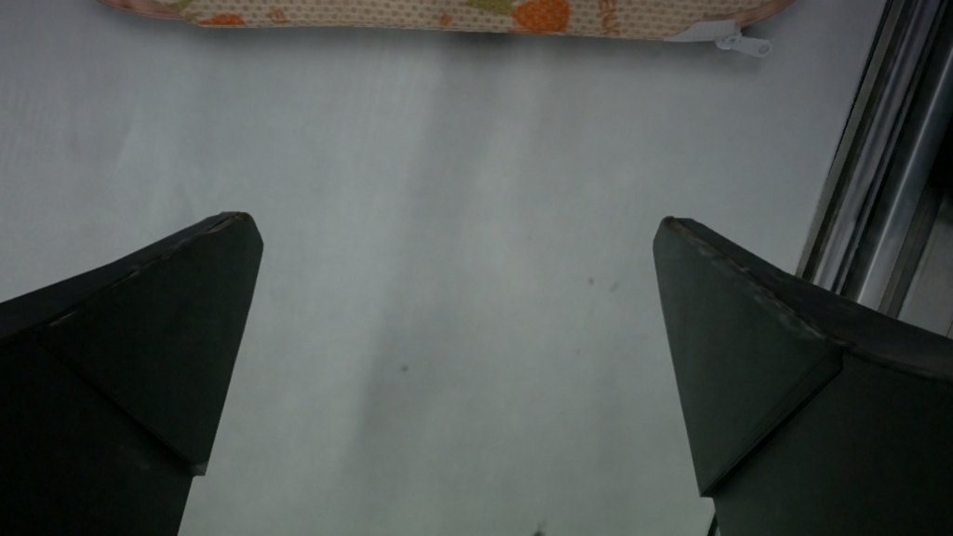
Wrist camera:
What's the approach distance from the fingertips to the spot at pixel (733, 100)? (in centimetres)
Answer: Approx. 12.0 cm.
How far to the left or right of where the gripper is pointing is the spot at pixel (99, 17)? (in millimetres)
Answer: Close to 149 mm to the left.
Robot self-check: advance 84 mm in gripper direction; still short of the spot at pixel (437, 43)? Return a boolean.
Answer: True
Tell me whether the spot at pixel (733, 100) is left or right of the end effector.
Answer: My answer: right.
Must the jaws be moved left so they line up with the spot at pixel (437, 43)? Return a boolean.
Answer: True
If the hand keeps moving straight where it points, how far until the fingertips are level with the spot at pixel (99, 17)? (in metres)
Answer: 0.146 m in the pointing direction.
